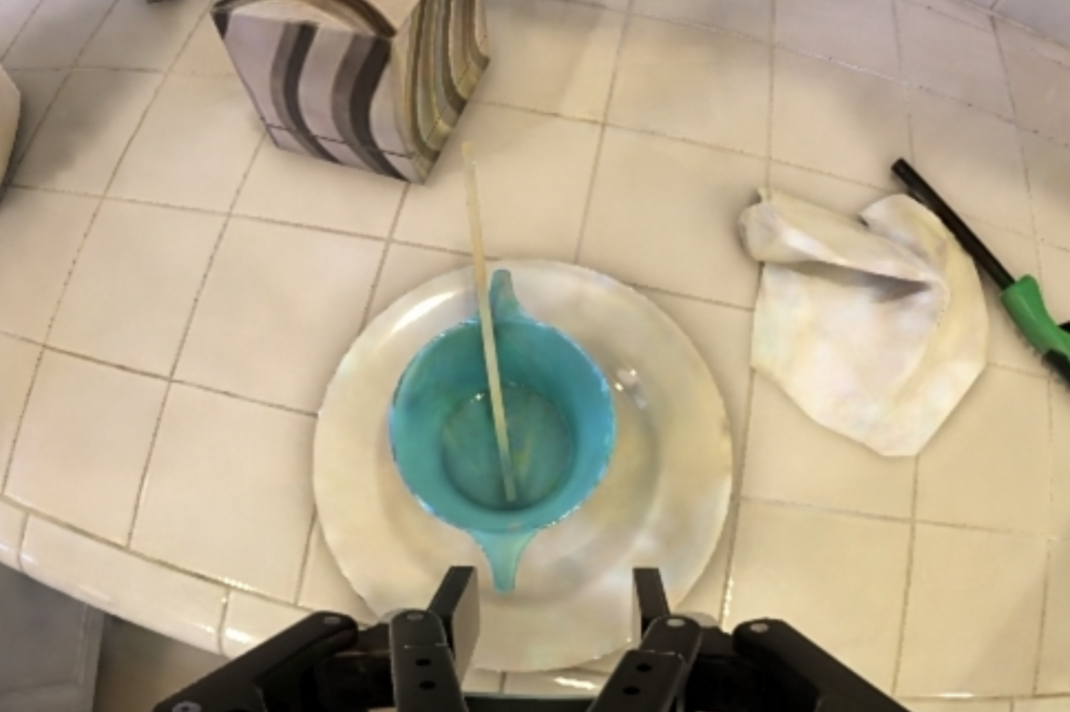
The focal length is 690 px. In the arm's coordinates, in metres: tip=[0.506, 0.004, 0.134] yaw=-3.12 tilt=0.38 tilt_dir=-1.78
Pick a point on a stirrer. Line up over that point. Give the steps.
Stirrer: at (507, 480)
Spot straight below the gripper: (546, 585)
Error right in the picture ≈ -0.020 m
Error up in the picture ≈ 0.050 m
Picture right, in the arm's axes = (cos(yaw), sin(yaw)) = (cos(-3.12), sin(-3.12)) = (-1.000, -0.022)
Picture up, in the arm's axes = (-sin(yaw), cos(yaw)) = (0.022, -1.000)
Move = error right × picture right + error up × picture up = -0.020 × (-1.000, -0.022) + 0.050 × (0.022, -1.000) = (0.021, -0.050) m
Goal = tip + move = (0.506, 0.004) + (0.021, -0.050) = (0.527, -0.046) m
Length of the move = √(0.021² + (-0.050)²) = 0.054 m
Already lined up (within 0.02 m)? 0.054 ≥ 0.02, so no
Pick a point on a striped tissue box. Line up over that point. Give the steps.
Striped tissue box: at (321, 32)
Spot straight below the gripper: (546, 585)
Error right in the picture ≈ -0.116 m
Error up in the picture ≈ 0.242 m
Picture right, in the arm's axes = (cos(yaw), sin(yaw)) = (cos(-3.12), sin(-3.12)) = (-1.000, -0.022)
Picture up, in the arm's axes = (-sin(yaw), cos(yaw)) = (0.022, -1.000)
Move = error right × picture right + error up × picture up = -0.116 × (-1.000, -0.022) + 0.242 × (0.022, -1.000) = (0.121, -0.239) m
Goal = tip + move = (0.506, 0.004) + (0.121, -0.239) = (0.627, -0.235) m
Length of the move = √(0.121² + (-0.239)²) = 0.268 m
Already lined up (within 0.02 m)? 0.268 ≥ 0.02, so no
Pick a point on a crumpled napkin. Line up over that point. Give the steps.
Crumpled napkin: at (861, 308)
Spot straight below the gripper: (546, 585)
Error right in the picture ≈ 0.186 m
Error up in the picture ≈ 0.156 m
Picture right, in the arm's axes = (cos(yaw), sin(yaw)) = (cos(-3.12), sin(-3.12)) = (-1.000, -0.022)
Picture up, in the arm's axes = (-sin(yaw), cos(yaw)) = (0.022, -1.000)
Move = error right × picture right + error up × picture up = 0.186 × (-1.000, -0.022) + 0.156 × (0.022, -1.000) = (-0.183, -0.160) m
Goal = tip + move = (0.506, 0.004) + (-0.183, -0.160) = (0.323, -0.156) m
Length of the move = √((-0.183)² + (-0.160)²) = 0.243 m
Already lined up (within 0.02 m)? 0.243 ≥ 0.02, so no
